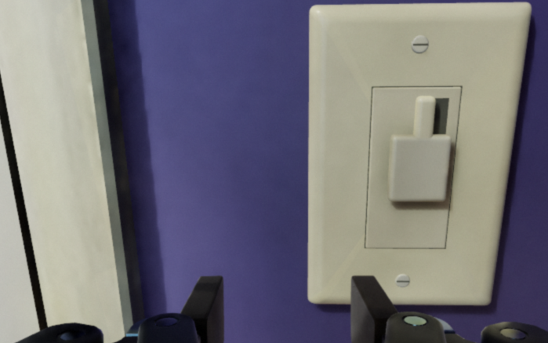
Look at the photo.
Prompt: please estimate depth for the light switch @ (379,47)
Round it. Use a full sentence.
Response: Measured from the camera, the light switch @ (379,47) is 0.18 m away.

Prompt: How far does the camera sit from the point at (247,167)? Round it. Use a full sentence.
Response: The z-distance from the camera to the point at (247,167) is 0.20 m.

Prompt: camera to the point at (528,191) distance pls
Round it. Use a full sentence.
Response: From the viewpoint of this photo, the point at (528,191) is 0.20 m away.

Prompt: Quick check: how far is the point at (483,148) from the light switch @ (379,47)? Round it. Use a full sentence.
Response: Between the point at (483,148) and the light switch @ (379,47), the distance is 0.06 m.

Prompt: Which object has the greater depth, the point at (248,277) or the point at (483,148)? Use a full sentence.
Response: Checking the point at (248,277) against the point at (483,148), the farther from the camera turns out to be the point at (248,277).

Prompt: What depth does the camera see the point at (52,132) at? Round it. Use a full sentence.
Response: The distance from the camera to the point at (52,132) is 0.19 m.

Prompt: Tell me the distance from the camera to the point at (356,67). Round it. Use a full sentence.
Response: The distance between the lens and the point at (356,67) is 0.18 m.

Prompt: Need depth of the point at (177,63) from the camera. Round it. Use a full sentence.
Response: The z-distance from the camera to the point at (177,63) is 0.19 m.

